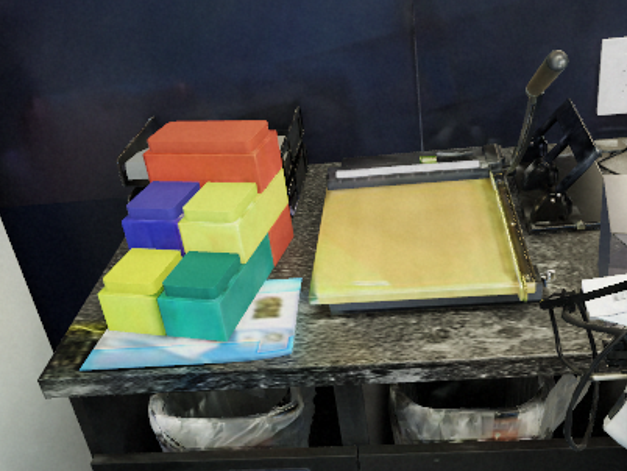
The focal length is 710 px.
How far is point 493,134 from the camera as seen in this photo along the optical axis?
4.662ft

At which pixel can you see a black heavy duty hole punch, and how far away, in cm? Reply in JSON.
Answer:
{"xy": [557, 203], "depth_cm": 112.2}

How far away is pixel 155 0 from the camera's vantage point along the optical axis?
1.338 meters

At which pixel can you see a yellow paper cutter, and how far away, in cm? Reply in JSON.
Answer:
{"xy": [368, 226], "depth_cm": 113.3}

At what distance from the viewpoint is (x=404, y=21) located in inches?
51.92

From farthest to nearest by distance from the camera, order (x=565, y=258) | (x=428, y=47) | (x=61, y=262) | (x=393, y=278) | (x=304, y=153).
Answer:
(x=61, y=262)
(x=304, y=153)
(x=428, y=47)
(x=565, y=258)
(x=393, y=278)

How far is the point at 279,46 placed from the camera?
1.363 m

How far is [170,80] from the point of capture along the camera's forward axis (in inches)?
55.84

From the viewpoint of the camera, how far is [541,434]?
43.18 inches

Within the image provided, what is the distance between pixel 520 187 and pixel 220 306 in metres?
0.583

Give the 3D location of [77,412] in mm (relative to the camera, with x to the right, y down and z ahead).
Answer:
(-351, 262, 1075)

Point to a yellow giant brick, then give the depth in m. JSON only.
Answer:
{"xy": [142, 284], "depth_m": 1.008}

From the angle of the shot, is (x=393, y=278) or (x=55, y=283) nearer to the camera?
(x=393, y=278)

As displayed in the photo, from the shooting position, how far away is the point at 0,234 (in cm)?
143.3

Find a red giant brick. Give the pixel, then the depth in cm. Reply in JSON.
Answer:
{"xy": [191, 161], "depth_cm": 110.7}

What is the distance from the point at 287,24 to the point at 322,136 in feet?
0.781

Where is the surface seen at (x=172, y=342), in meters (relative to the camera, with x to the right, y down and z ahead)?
(-0.201, 0.152, 1.028)

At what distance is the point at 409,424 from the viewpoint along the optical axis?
3.669 feet

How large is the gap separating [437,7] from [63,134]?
0.811m

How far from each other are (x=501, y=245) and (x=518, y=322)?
4.92 inches

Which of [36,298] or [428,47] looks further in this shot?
[36,298]
